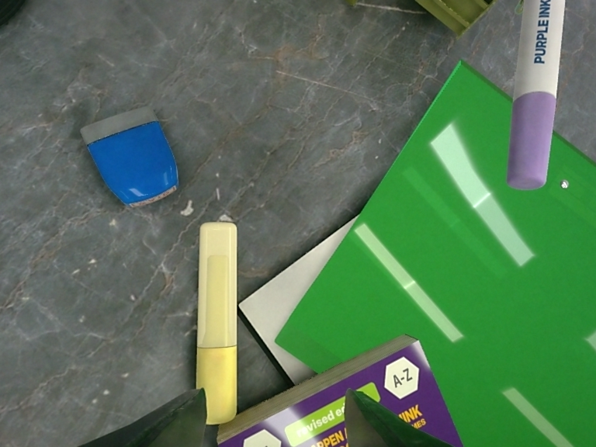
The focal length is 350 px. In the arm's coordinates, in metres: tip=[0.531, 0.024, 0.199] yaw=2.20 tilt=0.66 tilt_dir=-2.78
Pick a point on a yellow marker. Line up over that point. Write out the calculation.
Yellow marker: at (217, 331)
Going straight down, the gripper lands at: (242, 327)
Error right in the picture ≈ -0.017 m
Error up in the picture ≈ 0.001 m
Picture right, in the arm's axes = (cos(yaw), sin(yaw)) = (cos(2.20), sin(2.20)) = (-0.589, 0.808)
Picture up, in the arm's axes = (-sin(yaw), cos(yaw)) = (-0.808, -0.589)
Move = error right * picture right + error up * picture up = -0.017 * (-0.589, 0.808) + 0.001 * (-0.808, -0.589) = (0.009, -0.014) m
New position = tip + move = (0.531, 0.024) + (0.009, -0.014) = (0.540, 0.010) m
Distance to move = sqrt(0.009^2 + (-0.014)^2) = 0.017 m
Lined up already (within 0.02 m)? 0.017 < 0.02, so yes
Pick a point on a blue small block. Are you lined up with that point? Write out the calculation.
Blue small block: at (133, 175)
Going straight down, the gripper lands at: (242, 327)
Error right in the picture ≈ -0.068 m
Error up in the picture ≈ 0.092 m
Picture right, in the arm's axes = (cos(yaw), sin(yaw)) = (cos(2.20), sin(2.20)) = (-0.589, 0.808)
Picture up, in the arm's axes = (-sin(yaw), cos(yaw)) = (-0.808, -0.589)
Move = error right * picture right + error up * picture up = -0.068 * (-0.589, 0.808) + 0.092 * (-0.808, -0.589) = (-0.034, -0.109) m
New position = tip + move = (0.531, 0.024) + (-0.034, -0.109) = (0.497, -0.085) m
Distance to move = sqrt((-0.034)^2 + (-0.109)^2) = 0.114 m
Lined up (within 0.02 m)? 0.114 >= 0.02, so no
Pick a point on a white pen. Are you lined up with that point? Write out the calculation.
White pen: at (543, 42)
Going straight down, the gripper lands at: (242, 327)
Error right in the picture ≈ 0.088 m
Error up in the picture ≈ 0.111 m
Picture right, in the arm's axes = (cos(yaw), sin(yaw)) = (cos(2.20), sin(2.20)) = (-0.589, 0.808)
Picture up, in the arm's axes = (-sin(yaw), cos(yaw)) = (-0.808, -0.589)
Move = error right * picture right + error up * picture up = 0.088 * (-0.589, 0.808) + 0.111 * (-0.808, -0.589) = (-0.142, 0.006) m
New position = tip + move = (0.531, 0.024) + (-0.142, 0.006) = (0.389, 0.030) m
Distance to move = sqrt((-0.142)^2 + 0.006^2) = 0.142 m
Lined up (within 0.02 m)? 0.142 >= 0.02, so no
